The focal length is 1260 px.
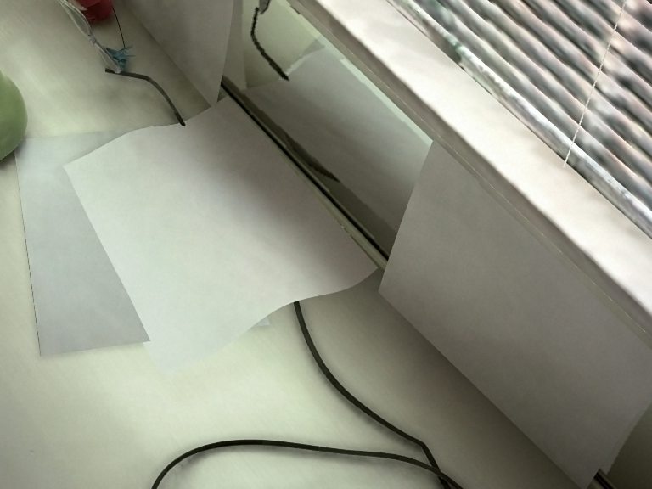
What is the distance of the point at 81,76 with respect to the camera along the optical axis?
4.593 feet

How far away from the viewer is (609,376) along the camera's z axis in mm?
1039

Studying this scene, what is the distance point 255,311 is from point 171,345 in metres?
0.085

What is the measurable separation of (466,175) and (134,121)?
1.437 feet

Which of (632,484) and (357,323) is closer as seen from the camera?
(632,484)

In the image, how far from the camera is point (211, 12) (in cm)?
132.8

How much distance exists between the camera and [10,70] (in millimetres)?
1394

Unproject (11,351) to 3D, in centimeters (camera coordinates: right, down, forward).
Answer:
(-29.0, 9.9, 116.1)

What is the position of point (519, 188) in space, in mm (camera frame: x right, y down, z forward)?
(149, -43, 968)

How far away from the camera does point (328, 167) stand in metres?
1.283

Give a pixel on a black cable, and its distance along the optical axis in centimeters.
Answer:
(312, 349), 119.2 centimeters

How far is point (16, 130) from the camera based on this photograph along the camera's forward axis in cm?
129.6

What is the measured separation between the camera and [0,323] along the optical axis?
3.870ft

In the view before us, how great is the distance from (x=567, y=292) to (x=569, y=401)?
0.372 ft

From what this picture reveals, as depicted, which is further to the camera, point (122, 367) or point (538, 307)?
point (122, 367)

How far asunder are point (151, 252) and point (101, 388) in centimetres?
15.9

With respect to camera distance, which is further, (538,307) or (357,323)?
(357,323)

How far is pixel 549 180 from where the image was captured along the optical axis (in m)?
0.975
